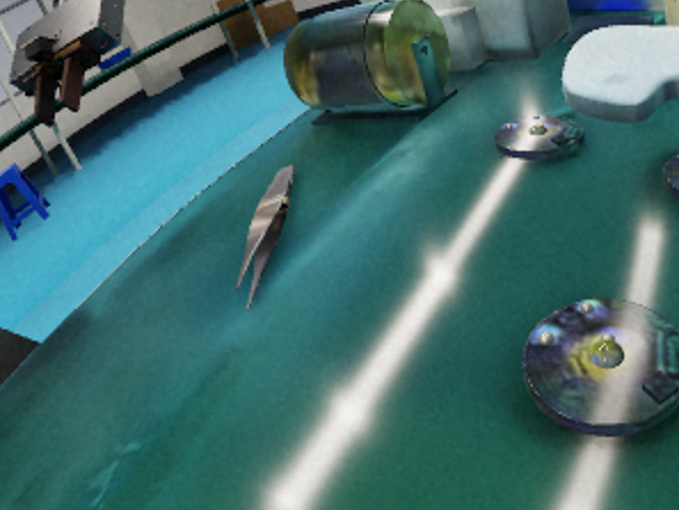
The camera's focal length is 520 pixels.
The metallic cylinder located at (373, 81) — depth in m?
~0.265 m.

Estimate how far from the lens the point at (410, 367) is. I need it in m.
~0.131 m.

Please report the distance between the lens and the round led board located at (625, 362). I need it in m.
~0.103 m.

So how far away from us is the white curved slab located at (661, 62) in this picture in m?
~0.221 m.

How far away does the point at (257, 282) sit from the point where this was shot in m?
~0.187 m.

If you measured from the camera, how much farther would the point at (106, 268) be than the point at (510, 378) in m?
~1.908 m.

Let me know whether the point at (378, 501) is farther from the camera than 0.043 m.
Yes.

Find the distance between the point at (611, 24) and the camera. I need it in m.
~0.348 m.

